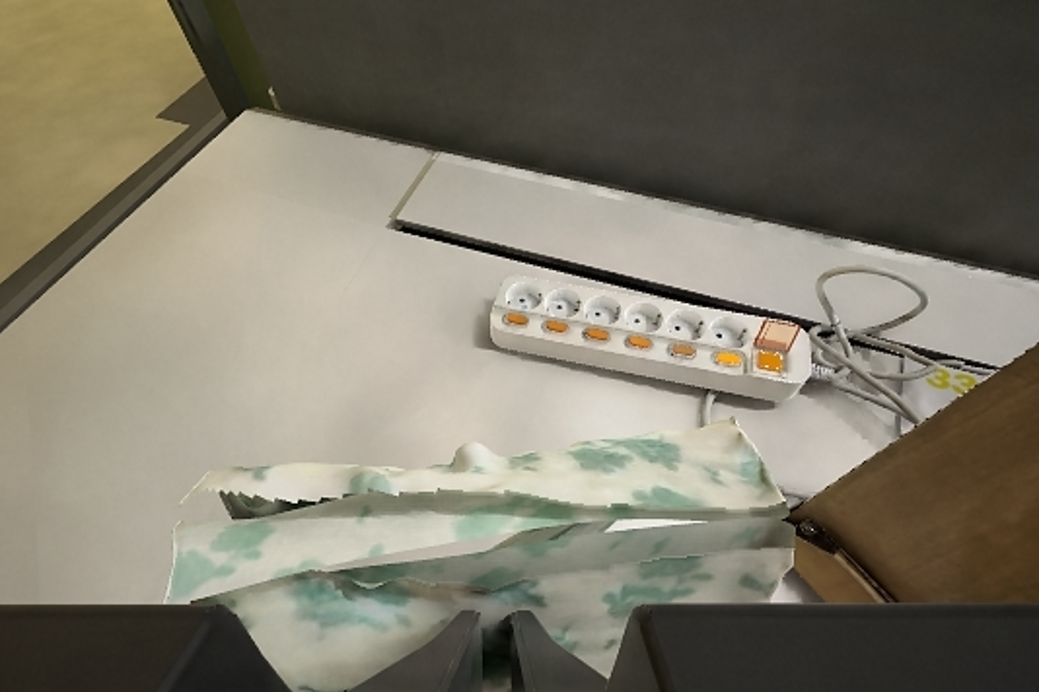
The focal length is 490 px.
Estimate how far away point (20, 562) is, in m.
0.42
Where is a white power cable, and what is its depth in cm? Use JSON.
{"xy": [878, 385], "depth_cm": 45.7}
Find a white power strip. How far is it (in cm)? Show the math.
Location: (606, 343)
Edge pixels: (492, 305), (832, 371)
Apparent span = √((832 − 492)² + (371 − 305)²) = 346 px
Real span ≈ 34.0 cm
Depth = focal length × real span / apparent span = 490 × 34.0 / 346 = 48.2 cm
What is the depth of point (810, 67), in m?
0.50
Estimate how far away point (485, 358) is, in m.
0.53
